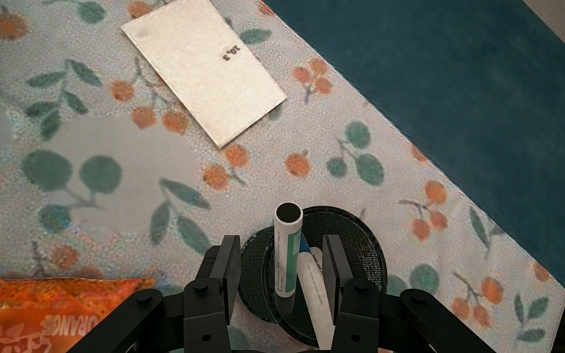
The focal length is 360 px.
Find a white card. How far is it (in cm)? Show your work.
Position in the image: (184, 46)
Edge pixels: (159, 7), (253, 123)
Span in the image = sqrt((253 - 159)^2 + (123 - 7)^2) = 149 px
Actual span ≈ 14.2 cm
Depth = focal length * actual span / span in the image = 360 * 14.2 / 149 = 34.3 cm
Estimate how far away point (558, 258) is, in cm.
43.6
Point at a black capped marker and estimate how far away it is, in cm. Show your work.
Position in the image: (285, 257)
Edge pixels: (274, 249), (299, 249)
Span in the image = 299 - 274 = 25 px
Actual span ≈ 1.5 cm
Depth = focal length * actual span / span in the image = 360 * 1.5 / 25 = 21.6 cm
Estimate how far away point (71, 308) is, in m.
0.243
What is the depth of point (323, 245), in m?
0.170
